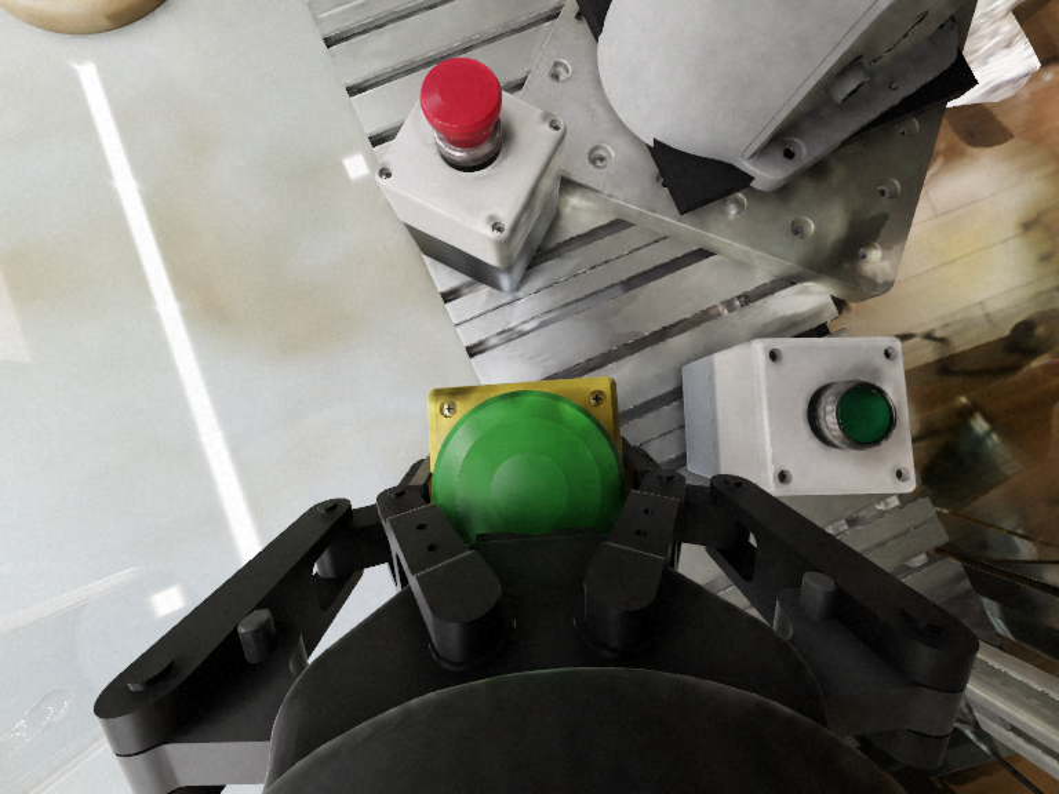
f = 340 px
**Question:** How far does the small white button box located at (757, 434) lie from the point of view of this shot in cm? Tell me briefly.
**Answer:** It's 15.1 cm away.

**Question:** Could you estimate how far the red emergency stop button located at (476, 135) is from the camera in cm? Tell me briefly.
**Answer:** Somewhere near 13.8 cm.

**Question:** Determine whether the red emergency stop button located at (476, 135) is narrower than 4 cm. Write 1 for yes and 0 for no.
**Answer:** 0

